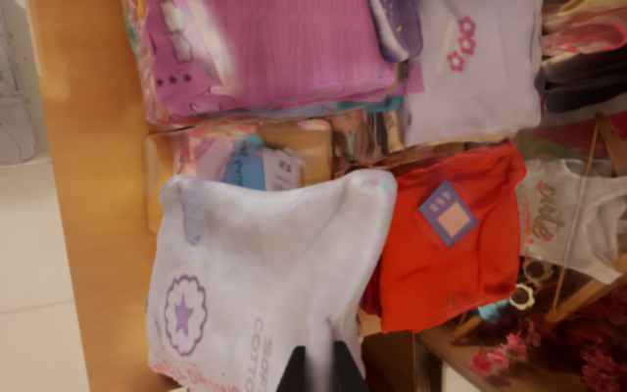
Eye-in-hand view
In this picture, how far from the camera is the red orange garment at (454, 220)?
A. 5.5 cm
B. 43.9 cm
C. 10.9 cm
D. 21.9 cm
B
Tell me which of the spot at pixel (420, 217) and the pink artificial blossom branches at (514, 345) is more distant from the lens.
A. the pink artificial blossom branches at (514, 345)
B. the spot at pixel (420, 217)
A
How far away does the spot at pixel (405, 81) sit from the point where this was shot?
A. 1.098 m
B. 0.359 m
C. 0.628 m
B
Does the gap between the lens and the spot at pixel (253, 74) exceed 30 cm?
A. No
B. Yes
A
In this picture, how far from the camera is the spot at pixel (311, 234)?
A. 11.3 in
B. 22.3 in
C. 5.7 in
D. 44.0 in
C
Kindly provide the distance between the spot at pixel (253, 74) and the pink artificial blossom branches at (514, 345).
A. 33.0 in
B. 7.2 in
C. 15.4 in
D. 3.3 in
A
